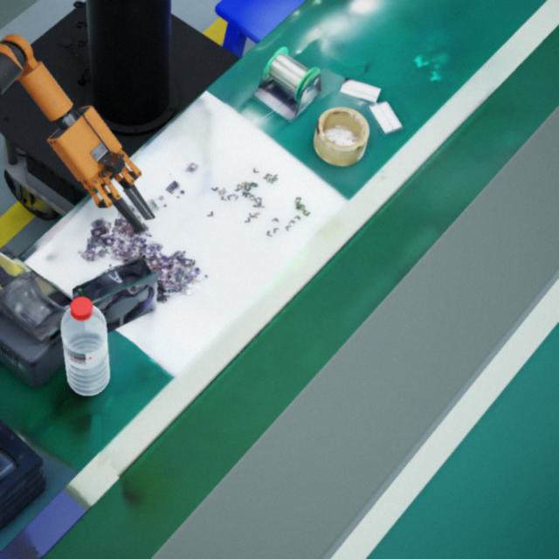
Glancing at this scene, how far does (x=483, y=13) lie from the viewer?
94.59 inches

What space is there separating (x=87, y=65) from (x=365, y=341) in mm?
1853

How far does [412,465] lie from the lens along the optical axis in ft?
6.262

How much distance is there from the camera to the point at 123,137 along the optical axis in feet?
8.369

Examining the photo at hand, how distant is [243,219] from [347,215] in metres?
0.175

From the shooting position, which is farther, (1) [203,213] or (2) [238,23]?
(2) [238,23]

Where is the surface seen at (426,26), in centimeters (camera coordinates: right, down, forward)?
(27.4, -47.0, 237.3)

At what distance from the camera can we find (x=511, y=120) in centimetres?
227.5

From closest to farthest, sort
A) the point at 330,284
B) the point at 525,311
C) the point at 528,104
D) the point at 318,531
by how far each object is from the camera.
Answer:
1. the point at 318,531
2. the point at 525,311
3. the point at 330,284
4. the point at 528,104

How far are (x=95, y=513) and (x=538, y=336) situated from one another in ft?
2.463

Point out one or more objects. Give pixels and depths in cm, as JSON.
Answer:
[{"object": "beige hollow cylinder", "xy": [330, 143], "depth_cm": 215.1}, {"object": "clear plastic water bottle", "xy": [85, 369], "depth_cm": 184.6}, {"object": "black fan", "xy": [123, 304], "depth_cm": 193.1}, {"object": "soldering iron holder", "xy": [35, 311], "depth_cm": 183.3}, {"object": "white work board", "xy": [214, 248], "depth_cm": 207.9}, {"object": "white block", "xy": [359, 92], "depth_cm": 226.9}]

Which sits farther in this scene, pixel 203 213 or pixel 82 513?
pixel 203 213

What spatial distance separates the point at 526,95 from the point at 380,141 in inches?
11.69

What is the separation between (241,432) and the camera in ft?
6.290

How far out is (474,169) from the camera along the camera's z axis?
2212mm

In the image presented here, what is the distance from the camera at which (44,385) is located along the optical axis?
1929 mm

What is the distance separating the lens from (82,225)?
2.081 metres

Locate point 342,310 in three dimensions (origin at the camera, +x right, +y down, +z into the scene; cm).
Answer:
(10.1, 5.0, 204.2)
